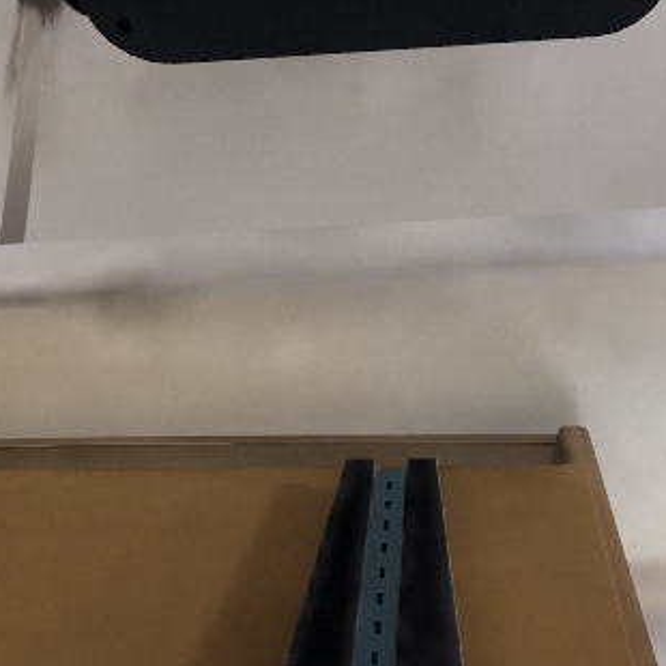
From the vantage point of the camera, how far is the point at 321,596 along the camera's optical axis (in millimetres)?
104

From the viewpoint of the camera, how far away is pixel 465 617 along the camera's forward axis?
0.129 meters

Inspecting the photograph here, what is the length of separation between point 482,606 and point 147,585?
0.054 m

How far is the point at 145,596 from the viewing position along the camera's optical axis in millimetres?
140

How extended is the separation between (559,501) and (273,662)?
55mm

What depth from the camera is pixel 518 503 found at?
0.146 metres

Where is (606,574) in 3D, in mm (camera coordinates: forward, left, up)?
(132, -46, -39)

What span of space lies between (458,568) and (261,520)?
3.6 centimetres

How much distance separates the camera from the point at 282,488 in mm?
156

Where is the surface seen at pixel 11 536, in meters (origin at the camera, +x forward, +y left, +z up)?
(0.153, 0.054, -0.034)

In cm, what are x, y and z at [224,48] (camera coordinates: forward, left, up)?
(62.4, 8.6, 23.2)

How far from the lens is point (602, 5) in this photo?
1.871 feet

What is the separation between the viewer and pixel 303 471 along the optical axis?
15.9 cm

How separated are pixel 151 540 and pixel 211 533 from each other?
0.033 ft

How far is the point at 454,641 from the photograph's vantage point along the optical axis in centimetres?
9.6

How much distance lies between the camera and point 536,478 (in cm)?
15.1
